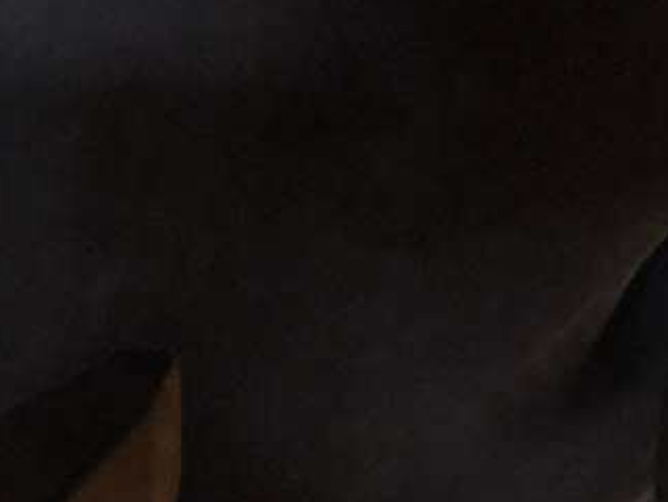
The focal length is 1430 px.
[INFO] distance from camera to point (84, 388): 9.4 centimeters
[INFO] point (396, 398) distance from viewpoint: 13.9 centimeters
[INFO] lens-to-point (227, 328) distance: 12.9 centimeters
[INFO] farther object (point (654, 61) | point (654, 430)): Point (654, 430)
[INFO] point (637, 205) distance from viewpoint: 13.7 centimeters
